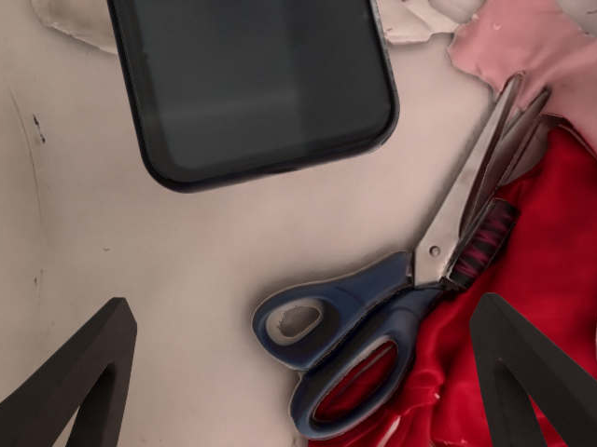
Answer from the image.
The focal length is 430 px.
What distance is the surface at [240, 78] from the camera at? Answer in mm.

133 millimetres

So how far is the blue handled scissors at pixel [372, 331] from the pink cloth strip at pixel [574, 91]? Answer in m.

0.175 metres

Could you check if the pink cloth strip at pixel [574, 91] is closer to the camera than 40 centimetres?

Yep

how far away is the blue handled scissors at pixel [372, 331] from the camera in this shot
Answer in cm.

24.9 centimetres

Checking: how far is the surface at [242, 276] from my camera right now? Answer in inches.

10.2 inches

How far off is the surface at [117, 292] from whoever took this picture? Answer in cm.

25.7 centimetres

